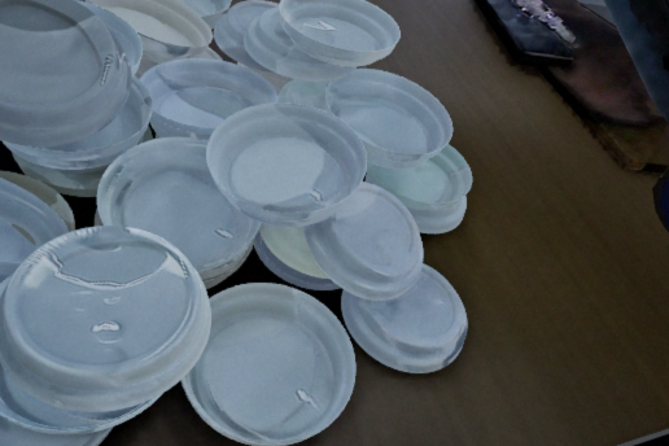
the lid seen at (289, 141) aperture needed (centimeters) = 9
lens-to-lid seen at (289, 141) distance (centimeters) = 33
